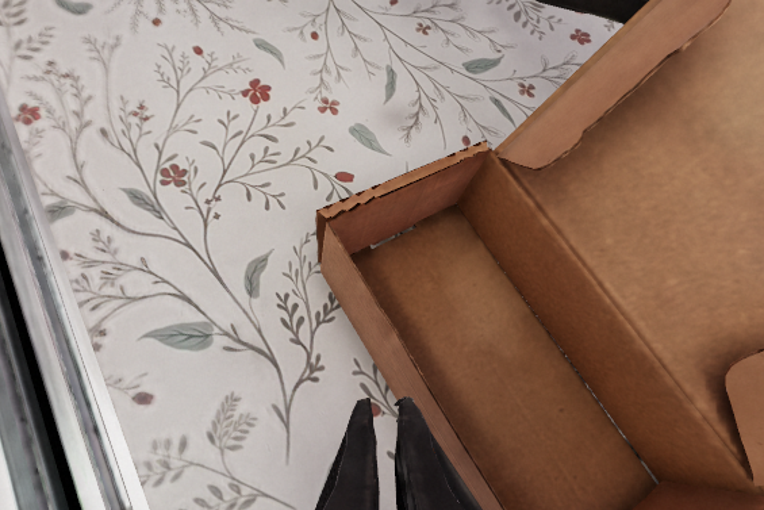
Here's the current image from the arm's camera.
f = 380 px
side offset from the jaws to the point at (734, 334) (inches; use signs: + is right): 5.0
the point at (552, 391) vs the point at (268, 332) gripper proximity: point at (268, 332)
